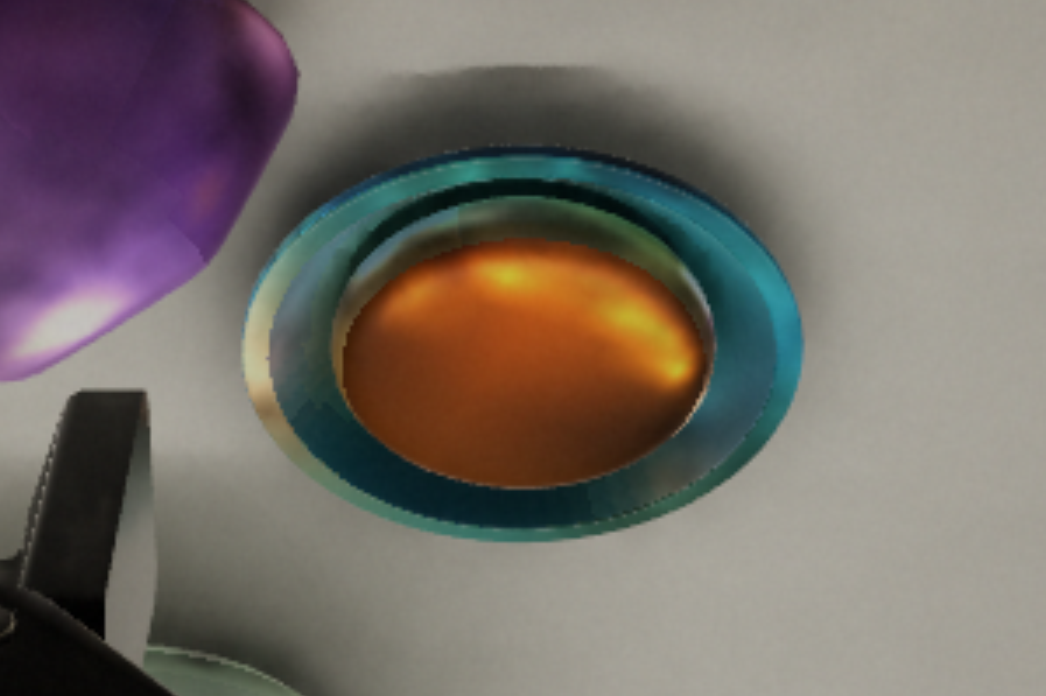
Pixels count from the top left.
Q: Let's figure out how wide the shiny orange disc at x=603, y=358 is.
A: 6.7 cm
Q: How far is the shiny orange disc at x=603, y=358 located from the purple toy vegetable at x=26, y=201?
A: 11.7 cm
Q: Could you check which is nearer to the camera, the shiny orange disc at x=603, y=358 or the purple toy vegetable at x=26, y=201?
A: the purple toy vegetable
